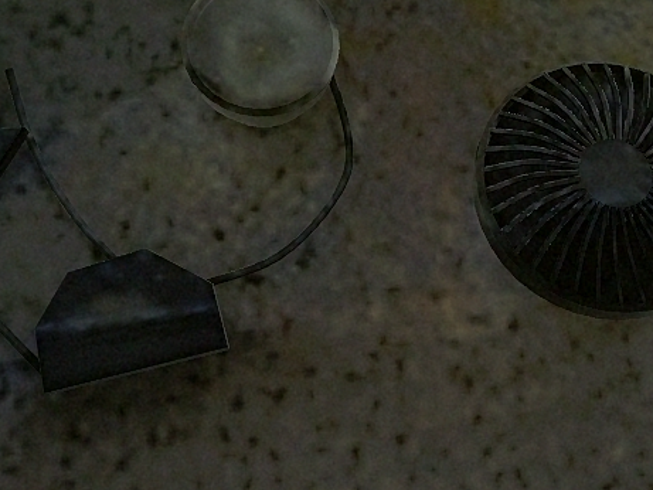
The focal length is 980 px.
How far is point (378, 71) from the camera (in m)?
0.824
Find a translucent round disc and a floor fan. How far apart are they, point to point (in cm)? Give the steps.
Translucent round disc: pixel (248, 57), depth ≈ 74.1 cm
Floor fan: pixel (646, 206), depth ≈ 72.1 cm
Gap across the image ≈ 31.8 cm
Depth gap = 74.1 − 72.1 = 2.0 cm
Distance = √(gap across the image² + depth gap²) = √(31.8² + 2.0²) = 31.9 cm
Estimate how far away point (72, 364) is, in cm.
70.1
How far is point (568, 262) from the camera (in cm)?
74.0
